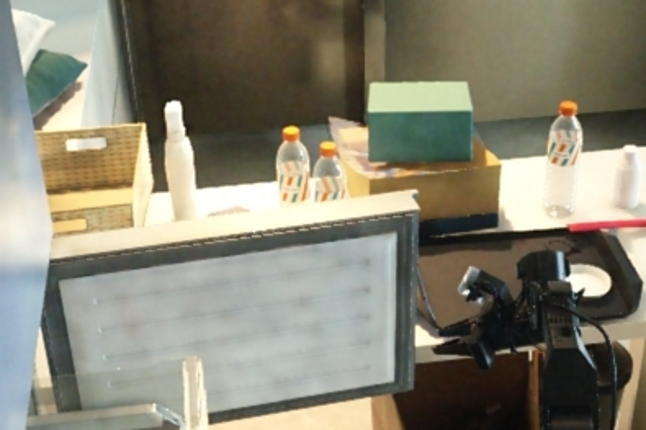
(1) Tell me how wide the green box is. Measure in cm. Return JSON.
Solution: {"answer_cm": 20}
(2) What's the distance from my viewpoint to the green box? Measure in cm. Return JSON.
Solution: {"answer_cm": 213}
